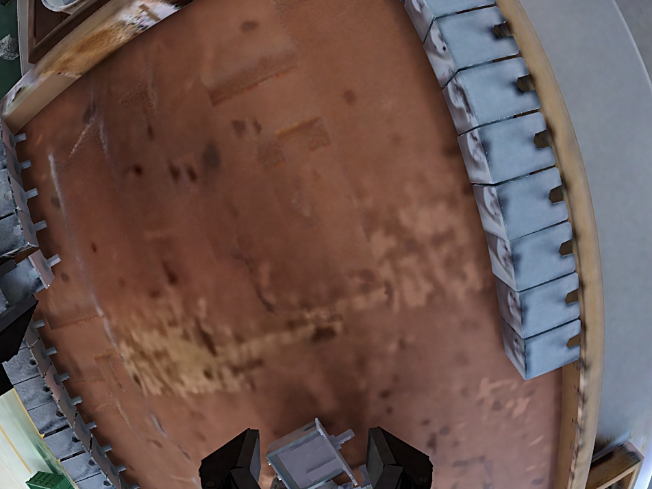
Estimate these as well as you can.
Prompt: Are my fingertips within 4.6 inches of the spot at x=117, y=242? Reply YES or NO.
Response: NO

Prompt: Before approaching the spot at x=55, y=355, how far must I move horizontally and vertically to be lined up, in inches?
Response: left: 8.2 inches, up: 0.8 inches

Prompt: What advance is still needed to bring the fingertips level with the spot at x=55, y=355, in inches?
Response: 2.1 inches

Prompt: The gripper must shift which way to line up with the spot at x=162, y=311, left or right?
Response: left

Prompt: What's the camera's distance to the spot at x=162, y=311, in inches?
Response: 7.4 inches

